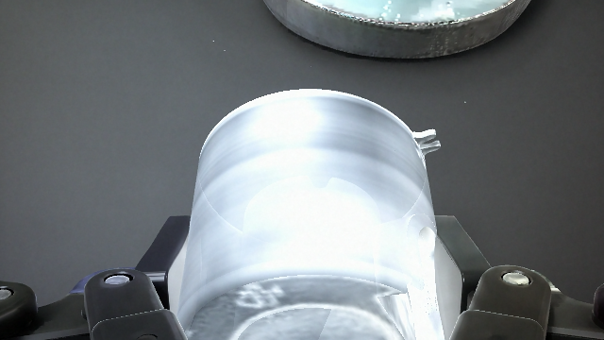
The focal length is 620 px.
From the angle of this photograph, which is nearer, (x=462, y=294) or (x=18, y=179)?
(x=462, y=294)

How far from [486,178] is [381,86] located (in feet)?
0.20

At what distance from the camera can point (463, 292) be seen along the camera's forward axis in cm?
11.7

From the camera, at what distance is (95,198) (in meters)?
0.25

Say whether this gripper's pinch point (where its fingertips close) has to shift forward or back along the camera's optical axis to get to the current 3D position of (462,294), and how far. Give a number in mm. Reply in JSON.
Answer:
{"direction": "back", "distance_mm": 42}

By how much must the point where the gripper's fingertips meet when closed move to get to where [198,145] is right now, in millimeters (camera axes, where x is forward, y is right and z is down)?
(100, -46, -29)

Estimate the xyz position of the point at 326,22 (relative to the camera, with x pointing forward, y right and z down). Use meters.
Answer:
(0.274, 0.011, -0.065)

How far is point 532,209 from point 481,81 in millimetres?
66

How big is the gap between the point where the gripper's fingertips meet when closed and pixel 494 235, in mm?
105

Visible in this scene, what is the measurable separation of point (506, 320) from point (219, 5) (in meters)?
0.25

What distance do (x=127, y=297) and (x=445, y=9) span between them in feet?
0.69

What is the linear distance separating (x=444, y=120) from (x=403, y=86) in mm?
25

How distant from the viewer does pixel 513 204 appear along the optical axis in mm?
243

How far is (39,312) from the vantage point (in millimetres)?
110

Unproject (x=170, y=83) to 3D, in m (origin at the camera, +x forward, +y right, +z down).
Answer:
(0.278, -0.059, -0.039)

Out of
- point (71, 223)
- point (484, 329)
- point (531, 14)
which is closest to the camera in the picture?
point (484, 329)

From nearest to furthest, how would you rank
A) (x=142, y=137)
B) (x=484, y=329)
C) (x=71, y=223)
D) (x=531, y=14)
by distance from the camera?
1. (x=484, y=329)
2. (x=71, y=223)
3. (x=142, y=137)
4. (x=531, y=14)

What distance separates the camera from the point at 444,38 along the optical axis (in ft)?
0.90

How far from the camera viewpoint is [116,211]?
0.24 m

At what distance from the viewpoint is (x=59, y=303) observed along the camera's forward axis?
113 millimetres

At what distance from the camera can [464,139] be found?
260 millimetres

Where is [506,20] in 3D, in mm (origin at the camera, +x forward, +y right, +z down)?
(283, 93, -68)

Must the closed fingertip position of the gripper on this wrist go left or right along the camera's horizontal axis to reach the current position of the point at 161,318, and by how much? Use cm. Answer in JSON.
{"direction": "left", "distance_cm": 2.2}

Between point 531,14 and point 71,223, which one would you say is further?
point 531,14

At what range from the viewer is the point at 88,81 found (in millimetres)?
279

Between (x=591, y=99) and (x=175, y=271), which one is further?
(x=591, y=99)
